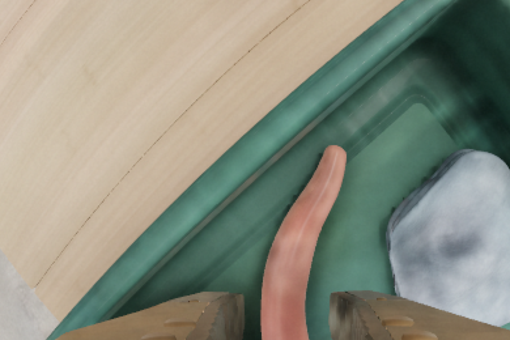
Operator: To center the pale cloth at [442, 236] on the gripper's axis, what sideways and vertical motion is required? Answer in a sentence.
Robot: Move 9.1 centimeters to the right and 1.3 centimeters up.
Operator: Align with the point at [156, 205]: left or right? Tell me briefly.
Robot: My answer: left.
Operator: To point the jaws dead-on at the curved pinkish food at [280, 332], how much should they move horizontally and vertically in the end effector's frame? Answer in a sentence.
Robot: To center the curved pinkish food at [280, 332] on the tool axis, the gripper moves 0.2 centimeters to the left and 3.3 centimeters down.
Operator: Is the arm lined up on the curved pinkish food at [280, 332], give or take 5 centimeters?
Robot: yes
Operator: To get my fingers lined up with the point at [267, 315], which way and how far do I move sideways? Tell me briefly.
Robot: Best guess: 0.9 centimeters to the left.
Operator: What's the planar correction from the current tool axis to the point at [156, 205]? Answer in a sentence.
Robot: To center the point at [156, 205] on the tool axis, the gripper moves 7.6 centimeters to the left and 2.9 centimeters up.
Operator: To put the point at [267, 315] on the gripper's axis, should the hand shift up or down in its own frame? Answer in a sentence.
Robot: In the gripper's frame, the vertical direction toward the point at [267, 315] is down.
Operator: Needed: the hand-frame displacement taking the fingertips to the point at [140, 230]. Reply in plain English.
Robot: To get to the point at [140, 230]: 8.7 centimeters to the left, 1.4 centimeters up and 6.6 centimeters forward.
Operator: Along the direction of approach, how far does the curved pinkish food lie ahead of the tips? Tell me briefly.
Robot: 3.5 centimeters in the pointing direction.
